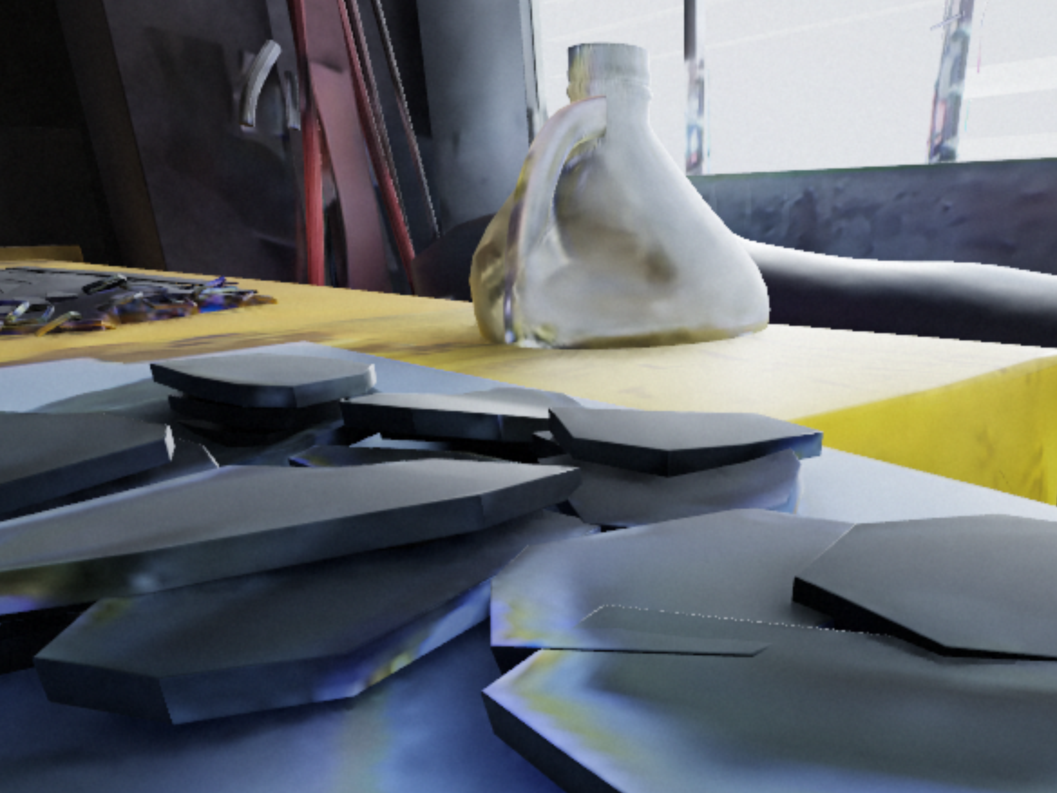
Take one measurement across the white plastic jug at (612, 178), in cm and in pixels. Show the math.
True span ≈ 14.9 cm
Edges: (605, 41), (622, 349)
Span in pixels = √((622 − 605)² + (349 − 41)²) = 308 px
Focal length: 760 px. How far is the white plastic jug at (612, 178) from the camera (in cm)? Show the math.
Distance = focal length × true span / span in pixels = 760 × 14.9 / 308 = 36.8 cm
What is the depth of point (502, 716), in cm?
6.3
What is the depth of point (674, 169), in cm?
38.3
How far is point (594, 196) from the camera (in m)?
0.36
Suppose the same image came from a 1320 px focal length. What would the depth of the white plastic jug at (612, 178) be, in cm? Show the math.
Distance = focal length × true span / span in pixels = 1320 × 14.9 / 308 = 63.9 cm
